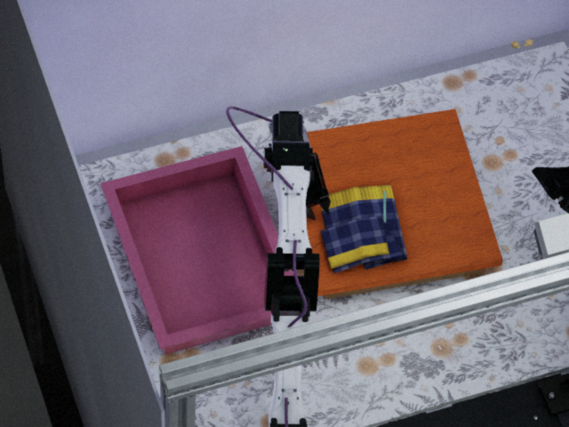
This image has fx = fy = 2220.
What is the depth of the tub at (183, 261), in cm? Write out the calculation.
True size ≈ 28.8 cm
Edge pixels: (132, 273), (272, 223)
Apparent size = sqrt((272 - 132)^2 + (273 - 223)^2) = 149 px
Depth = focal length * true size / apparent size = 2220 * 28.8 / 149 = 429.1 cm
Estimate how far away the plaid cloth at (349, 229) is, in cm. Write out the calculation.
True size ≈ 15.1 cm
Edge pixels: (321, 236), (399, 219)
Apparent size = sqrt((399 - 321)^2 + (236 - 219)^2) = 80 px
Depth = focal length * true size / apparent size = 2220 * 15.1 / 80 = 419.0 cm
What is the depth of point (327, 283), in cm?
415.4
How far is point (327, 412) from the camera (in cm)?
409.0
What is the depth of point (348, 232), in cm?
418.6
